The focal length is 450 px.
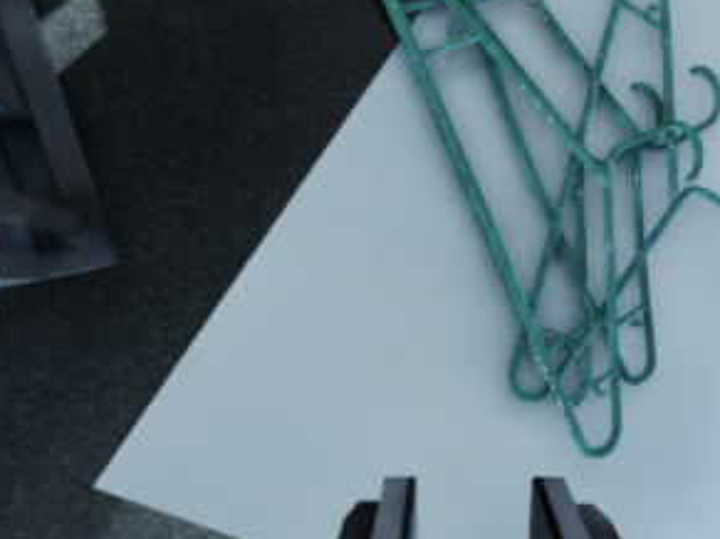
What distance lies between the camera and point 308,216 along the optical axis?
0.329m

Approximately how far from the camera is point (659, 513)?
398mm

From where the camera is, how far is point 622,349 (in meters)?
0.387

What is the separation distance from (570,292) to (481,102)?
0.182 metres

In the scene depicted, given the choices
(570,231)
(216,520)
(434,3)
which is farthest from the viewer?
(570,231)

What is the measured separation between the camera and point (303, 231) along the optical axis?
0.329 meters

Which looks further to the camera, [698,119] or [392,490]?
[698,119]

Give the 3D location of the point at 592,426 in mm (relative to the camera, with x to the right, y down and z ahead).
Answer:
(219, 149, 380)

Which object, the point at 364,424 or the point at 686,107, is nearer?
the point at 364,424

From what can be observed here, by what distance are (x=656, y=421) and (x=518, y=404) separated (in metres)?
0.169

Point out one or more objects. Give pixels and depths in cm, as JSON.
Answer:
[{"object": "green hanger", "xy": [397, 13], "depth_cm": 32.4}]

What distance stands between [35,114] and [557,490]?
1043mm

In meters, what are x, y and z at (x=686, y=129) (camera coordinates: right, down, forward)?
(0.293, -0.126, 0.357)

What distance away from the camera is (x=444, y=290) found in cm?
35.0

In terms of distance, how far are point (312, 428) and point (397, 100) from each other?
0.251m

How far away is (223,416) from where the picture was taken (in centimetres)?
31.9

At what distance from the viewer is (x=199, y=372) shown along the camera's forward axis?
12.43 inches

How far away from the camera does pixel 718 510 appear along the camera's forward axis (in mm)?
416
